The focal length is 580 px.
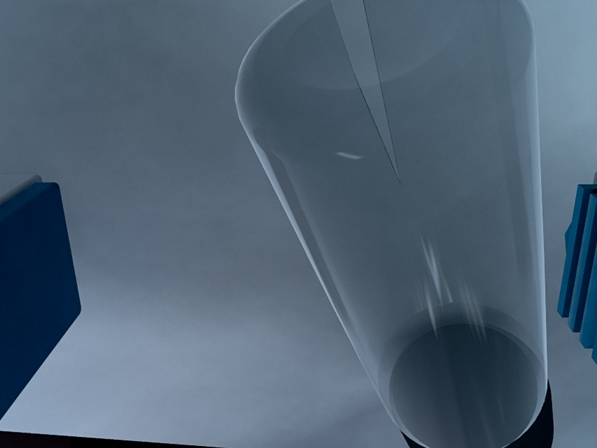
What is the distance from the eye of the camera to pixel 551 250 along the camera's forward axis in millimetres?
230

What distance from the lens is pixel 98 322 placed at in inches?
8.61

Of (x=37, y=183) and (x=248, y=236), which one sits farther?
(x=248, y=236)

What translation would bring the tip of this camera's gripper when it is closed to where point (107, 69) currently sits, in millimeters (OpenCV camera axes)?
(-51, -42, 61)

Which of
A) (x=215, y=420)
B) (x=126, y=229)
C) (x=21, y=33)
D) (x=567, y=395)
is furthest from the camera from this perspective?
(x=567, y=395)

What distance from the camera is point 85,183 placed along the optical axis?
171 mm

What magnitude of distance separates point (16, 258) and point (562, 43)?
151mm

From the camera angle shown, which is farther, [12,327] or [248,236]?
[248,236]

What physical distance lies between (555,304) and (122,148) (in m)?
0.199

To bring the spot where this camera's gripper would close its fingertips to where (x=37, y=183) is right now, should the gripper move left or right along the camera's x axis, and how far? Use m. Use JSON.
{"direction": "left", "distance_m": 0.039}

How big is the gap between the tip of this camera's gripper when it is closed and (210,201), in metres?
0.103

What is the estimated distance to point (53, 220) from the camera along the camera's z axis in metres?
0.081

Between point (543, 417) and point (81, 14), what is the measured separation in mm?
202

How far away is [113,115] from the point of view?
157mm

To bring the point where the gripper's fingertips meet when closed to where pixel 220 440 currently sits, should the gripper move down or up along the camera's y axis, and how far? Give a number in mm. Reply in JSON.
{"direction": "down", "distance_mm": 110}

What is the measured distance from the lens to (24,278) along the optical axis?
7.4cm

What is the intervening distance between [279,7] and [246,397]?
0.627 ft

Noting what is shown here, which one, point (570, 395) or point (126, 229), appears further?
point (570, 395)

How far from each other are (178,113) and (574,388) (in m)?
0.280

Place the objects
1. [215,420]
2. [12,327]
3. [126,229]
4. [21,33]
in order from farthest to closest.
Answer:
[215,420]
[126,229]
[21,33]
[12,327]

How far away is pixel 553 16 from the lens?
0.508 feet

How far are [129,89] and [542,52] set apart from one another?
0.373 feet

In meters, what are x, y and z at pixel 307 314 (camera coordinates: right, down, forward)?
(0.004, 0.037, 0.235)

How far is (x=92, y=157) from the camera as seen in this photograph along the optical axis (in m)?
0.165

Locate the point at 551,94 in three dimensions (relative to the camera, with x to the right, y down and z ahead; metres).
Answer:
(0.076, -0.039, 0.174)

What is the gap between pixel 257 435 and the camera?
1.006ft

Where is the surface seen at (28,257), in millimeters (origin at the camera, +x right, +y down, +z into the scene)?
(-34, 4, 74)
